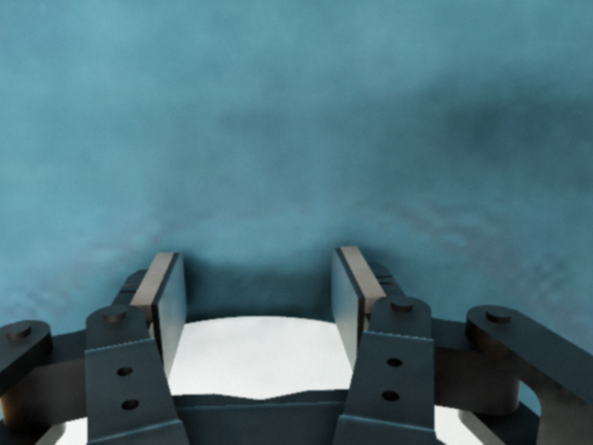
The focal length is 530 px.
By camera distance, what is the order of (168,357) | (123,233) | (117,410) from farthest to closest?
1. (123,233)
2. (168,357)
3. (117,410)

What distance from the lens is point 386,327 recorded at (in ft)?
0.350

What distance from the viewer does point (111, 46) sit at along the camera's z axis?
13.6cm

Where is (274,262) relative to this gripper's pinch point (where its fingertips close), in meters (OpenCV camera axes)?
(0.004, -0.007, 0.004)

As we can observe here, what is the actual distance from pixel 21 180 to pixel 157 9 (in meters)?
0.061

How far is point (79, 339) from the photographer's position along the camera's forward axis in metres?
0.111

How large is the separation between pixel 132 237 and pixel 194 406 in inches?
3.07

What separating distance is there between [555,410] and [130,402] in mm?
69

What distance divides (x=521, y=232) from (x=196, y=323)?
0.332ft

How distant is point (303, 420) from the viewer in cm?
8.1

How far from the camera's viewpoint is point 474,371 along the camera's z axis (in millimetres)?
109

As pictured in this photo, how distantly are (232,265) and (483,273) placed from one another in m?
0.076

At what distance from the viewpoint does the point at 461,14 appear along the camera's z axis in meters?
0.142

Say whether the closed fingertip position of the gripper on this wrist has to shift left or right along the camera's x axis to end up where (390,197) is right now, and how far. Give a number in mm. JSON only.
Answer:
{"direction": "right", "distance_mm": 38}

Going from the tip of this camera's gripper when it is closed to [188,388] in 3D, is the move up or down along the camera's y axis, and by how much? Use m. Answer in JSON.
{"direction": "down", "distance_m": 0.031}

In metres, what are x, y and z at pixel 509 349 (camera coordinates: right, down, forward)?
(0.039, 0.023, 0.099)

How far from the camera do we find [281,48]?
0.140 meters

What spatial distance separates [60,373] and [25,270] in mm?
61

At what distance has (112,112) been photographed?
0.462 feet

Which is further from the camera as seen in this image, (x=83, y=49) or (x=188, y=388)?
(x=188, y=388)

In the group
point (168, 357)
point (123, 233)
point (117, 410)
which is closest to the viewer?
point (117, 410)

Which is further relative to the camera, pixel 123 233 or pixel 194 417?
pixel 123 233

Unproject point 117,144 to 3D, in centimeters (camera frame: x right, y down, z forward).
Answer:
(-5.0, -2.2, 14.4)

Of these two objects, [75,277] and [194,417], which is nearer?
[194,417]

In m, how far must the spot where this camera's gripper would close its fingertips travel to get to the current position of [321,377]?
0.034

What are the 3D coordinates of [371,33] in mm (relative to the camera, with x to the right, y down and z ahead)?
(20, -50, 141)

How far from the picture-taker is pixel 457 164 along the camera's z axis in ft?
0.505
